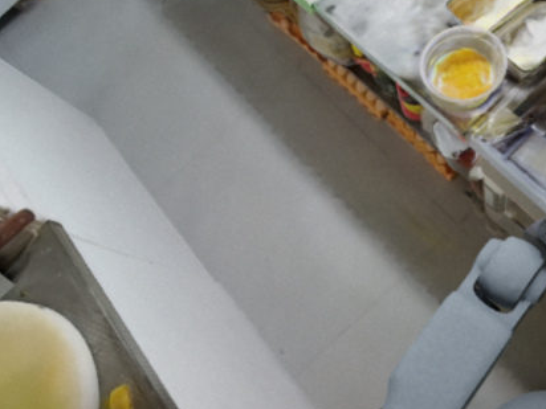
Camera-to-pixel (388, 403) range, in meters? 0.767
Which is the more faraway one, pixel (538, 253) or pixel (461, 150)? pixel (461, 150)
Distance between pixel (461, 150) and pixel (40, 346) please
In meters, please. 0.858
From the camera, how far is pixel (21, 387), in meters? 1.068
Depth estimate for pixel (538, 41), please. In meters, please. 0.988
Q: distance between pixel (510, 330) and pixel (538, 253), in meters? 0.108
